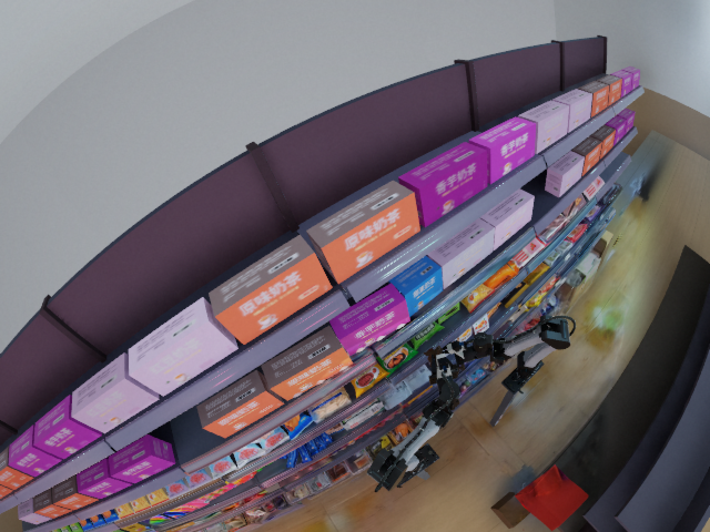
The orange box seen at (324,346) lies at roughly 37.7 in from the camera.
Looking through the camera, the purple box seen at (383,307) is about 39.4 in away.
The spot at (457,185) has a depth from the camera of 33.2 in.
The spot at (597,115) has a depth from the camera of 43.4 in.
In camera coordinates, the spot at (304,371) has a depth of 36.4 in.
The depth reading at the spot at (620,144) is 57.9 in.
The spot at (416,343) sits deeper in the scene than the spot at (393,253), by 17.7 in.
